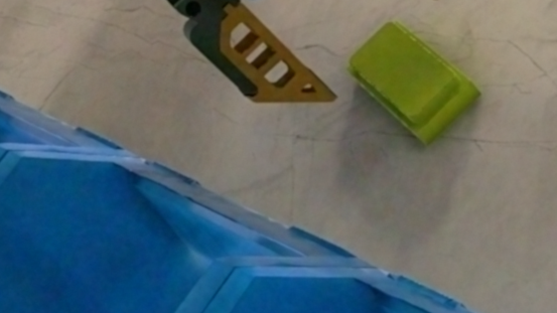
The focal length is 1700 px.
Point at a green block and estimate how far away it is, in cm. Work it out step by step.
Location: (413, 98)
Edges: (386, 108), (436, 52)
Apparent size = √((436 − 386)² + (108 − 52)²) = 75 px
Real size ≈ 3.2 cm
Distance from the camera = focal length × real size / apparent size = 1700 × 3.2 / 75 = 72.5 cm
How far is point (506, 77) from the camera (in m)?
0.706
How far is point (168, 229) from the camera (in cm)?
71.2
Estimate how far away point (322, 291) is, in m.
0.564
